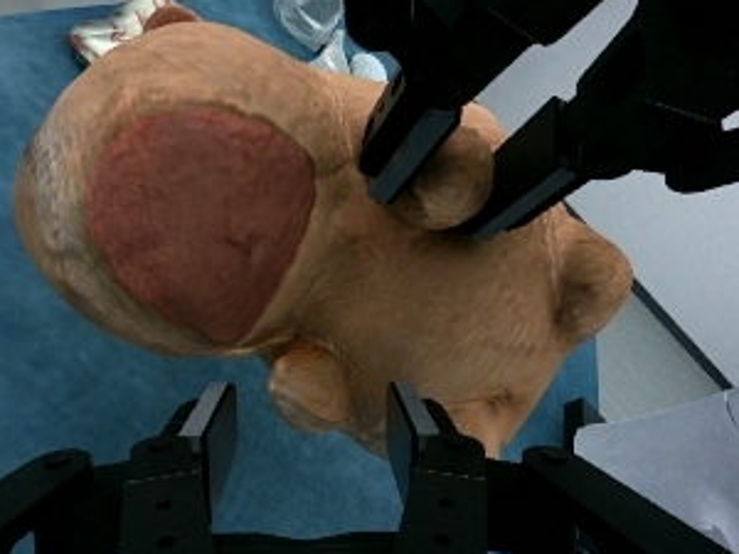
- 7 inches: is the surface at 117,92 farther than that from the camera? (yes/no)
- No.
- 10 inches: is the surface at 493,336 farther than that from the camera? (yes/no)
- No.
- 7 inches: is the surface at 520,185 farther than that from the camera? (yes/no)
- No.
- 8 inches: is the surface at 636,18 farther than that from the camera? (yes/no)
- No.
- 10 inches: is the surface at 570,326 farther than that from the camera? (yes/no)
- No.
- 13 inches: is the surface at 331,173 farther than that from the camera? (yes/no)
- No.
